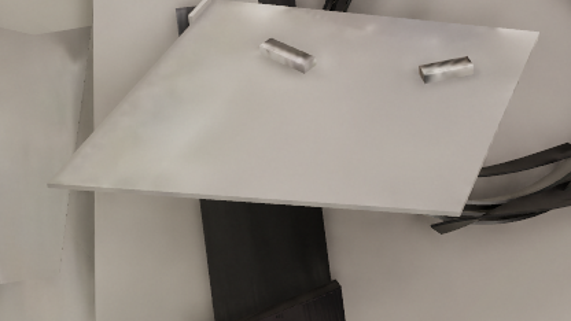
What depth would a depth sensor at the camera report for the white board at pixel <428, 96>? 0.893 m.
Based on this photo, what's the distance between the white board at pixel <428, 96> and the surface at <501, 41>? 0.079 m.
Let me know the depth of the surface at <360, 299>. 1.029 m.
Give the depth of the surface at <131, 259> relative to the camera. 1.023 m.
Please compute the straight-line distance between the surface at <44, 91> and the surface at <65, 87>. 0.016 m.
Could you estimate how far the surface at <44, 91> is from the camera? 1.130 m.
